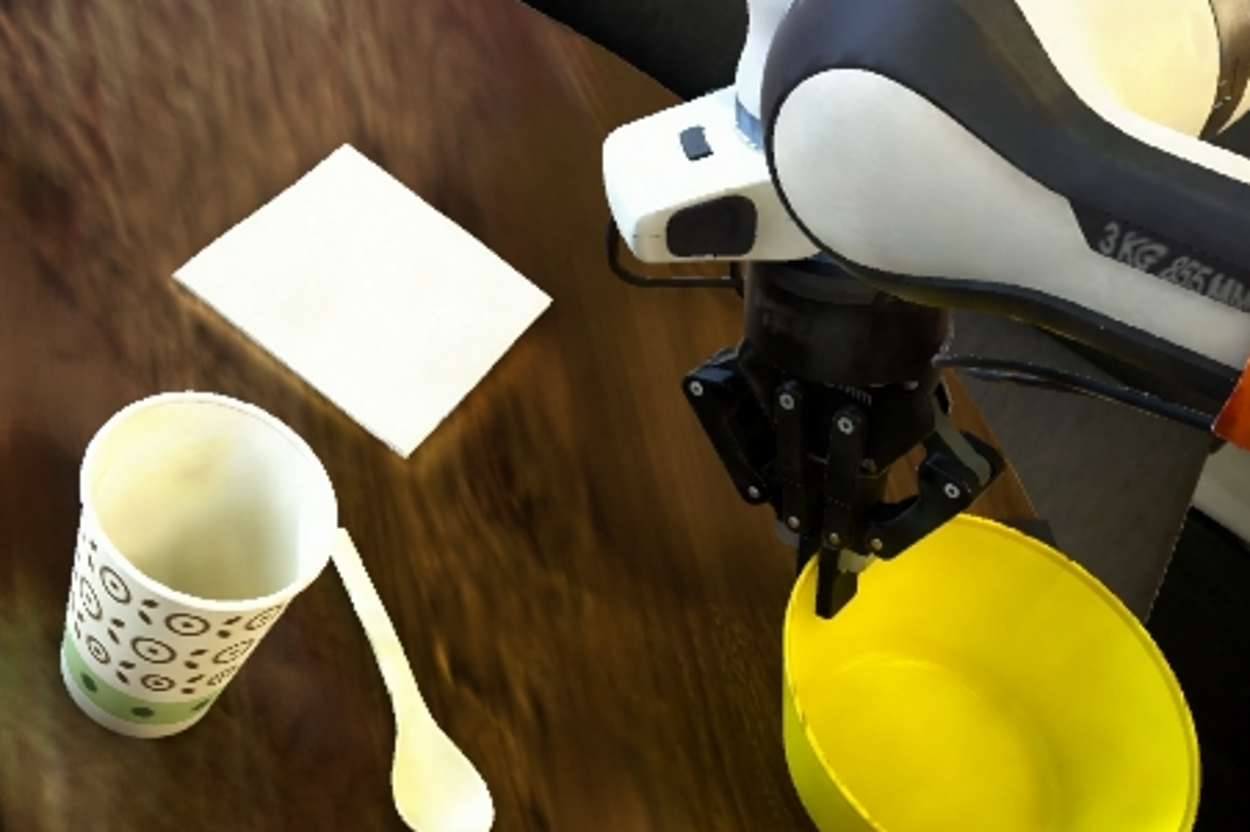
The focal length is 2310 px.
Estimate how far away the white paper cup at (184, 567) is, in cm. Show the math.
Actual size ~ 8.1 cm
Edges: (80, 482), (265, 634)
Apparent size = sqrt((265 - 80)**2 + (634 - 482)**2) = 239 px
Distance from the camera = focal length * actual size / apparent size = 2310 * 8.1 / 239 = 78.3 cm
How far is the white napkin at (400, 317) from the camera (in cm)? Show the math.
Actual size ~ 12.3 cm
Edges: (260, 207), (480, 381)
Apparent size = sqrt((480 - 260)**2 + (381 - 207)**2) = 280 px
Distance from the camera = focal length * actual size / apparent size = 2310 * 12.3 / 280 = 101.5 cm
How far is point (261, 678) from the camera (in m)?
0.866
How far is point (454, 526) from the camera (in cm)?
93.6
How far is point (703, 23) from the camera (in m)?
2.109
